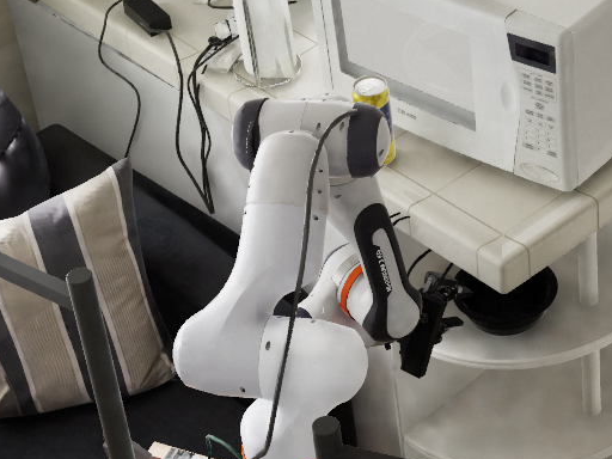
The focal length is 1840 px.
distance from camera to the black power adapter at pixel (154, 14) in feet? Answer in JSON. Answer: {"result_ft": 11.1}
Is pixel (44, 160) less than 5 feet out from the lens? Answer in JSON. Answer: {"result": false}
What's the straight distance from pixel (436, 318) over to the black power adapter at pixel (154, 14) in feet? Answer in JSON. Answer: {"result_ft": 2.8}
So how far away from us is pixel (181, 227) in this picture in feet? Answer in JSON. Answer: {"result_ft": 11.3}
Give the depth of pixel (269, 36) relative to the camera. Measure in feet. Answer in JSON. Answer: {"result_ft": 10.4}
